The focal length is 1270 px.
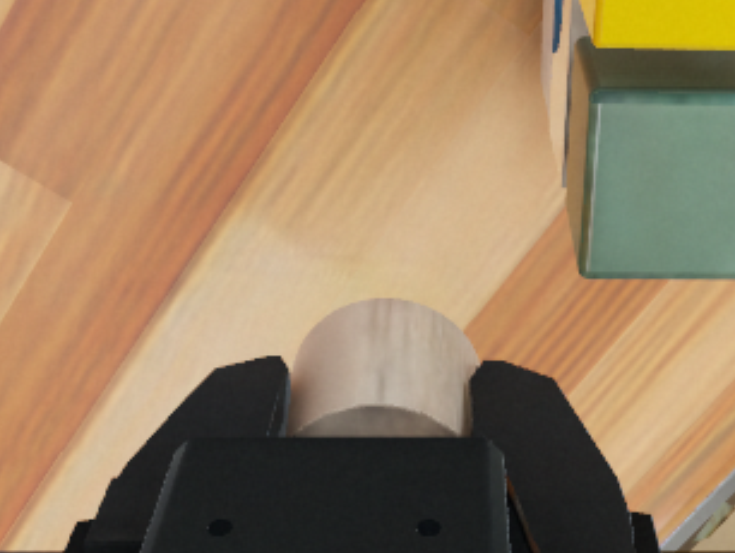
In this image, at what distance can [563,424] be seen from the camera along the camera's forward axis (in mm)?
159

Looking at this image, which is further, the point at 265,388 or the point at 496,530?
the point at 265,388

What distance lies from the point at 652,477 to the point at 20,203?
16.4cm

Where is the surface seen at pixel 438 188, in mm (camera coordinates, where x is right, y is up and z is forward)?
(16, 19, 282)

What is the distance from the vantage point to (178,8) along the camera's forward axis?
10.54 inches

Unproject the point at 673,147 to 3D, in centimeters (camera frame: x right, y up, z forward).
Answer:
(4.4, 1.9, 18.2)

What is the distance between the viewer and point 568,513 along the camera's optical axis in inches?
5.48

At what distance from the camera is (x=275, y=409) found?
6.39 inches

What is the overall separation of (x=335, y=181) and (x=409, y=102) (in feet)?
0.08

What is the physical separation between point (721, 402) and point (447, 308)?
0.234 ft

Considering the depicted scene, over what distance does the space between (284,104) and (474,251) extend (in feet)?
0.17

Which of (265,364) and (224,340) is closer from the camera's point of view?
(265,364)

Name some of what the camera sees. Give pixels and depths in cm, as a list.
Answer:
- green cube (695,150): 18.2 cm

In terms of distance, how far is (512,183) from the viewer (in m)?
0.28

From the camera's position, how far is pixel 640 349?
0.30 meters

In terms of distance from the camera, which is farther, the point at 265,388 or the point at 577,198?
the point at 577,198

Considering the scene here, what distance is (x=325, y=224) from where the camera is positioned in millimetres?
287

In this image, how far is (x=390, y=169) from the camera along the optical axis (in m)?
0.28
